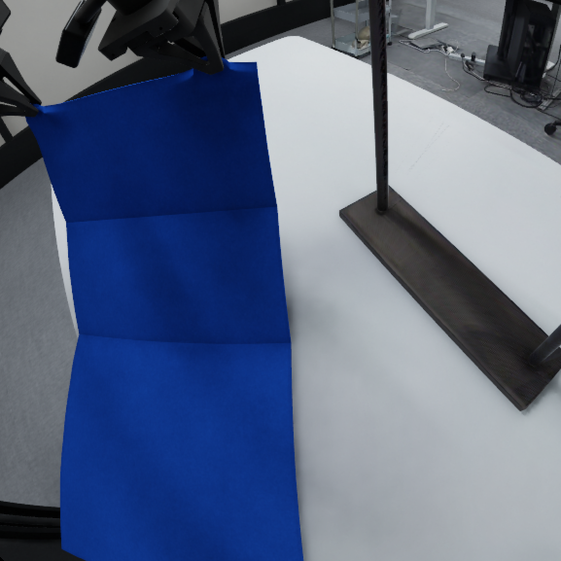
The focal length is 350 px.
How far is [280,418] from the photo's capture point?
347mm

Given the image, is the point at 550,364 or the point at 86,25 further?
the point at 550,364

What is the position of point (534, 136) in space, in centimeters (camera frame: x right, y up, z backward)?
(139.4, 75.2, -143.8)

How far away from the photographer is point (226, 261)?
0.383 metres

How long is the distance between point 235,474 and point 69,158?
1.273 feet

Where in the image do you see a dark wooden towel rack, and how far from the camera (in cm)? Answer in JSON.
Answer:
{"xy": [391, 228], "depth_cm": 42.3}

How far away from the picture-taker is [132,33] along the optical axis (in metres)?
0.165

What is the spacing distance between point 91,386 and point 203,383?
161 millimetres

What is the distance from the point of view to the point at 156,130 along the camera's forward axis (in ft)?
1.057

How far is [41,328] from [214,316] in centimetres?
153.4

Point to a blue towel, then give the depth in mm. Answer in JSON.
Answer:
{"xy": [143, 188], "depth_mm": 368}

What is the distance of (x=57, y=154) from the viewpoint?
0.355 m

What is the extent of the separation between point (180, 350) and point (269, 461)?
6.37 inches

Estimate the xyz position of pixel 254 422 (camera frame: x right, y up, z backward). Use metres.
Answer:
(-0.033, -0.149, -0.350)

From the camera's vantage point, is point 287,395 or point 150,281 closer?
point 287,395

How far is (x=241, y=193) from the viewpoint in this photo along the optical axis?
358 millimetres

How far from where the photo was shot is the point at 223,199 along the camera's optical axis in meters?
0.365

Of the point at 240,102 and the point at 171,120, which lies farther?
the point at 171,120

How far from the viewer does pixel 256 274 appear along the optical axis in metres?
0.380
